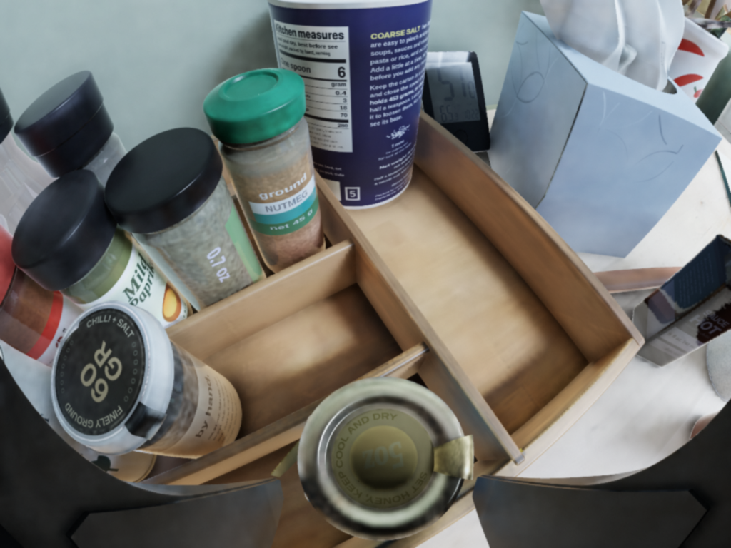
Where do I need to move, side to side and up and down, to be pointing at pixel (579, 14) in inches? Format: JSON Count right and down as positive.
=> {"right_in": 4.4, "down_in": -8.1}
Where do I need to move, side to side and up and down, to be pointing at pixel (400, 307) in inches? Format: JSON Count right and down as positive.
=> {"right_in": 0.4, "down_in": -1.8}
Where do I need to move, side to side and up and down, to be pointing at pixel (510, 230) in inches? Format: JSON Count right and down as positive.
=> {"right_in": 3.3, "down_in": -3.0}
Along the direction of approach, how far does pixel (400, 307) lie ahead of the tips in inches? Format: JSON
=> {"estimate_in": 2.6}
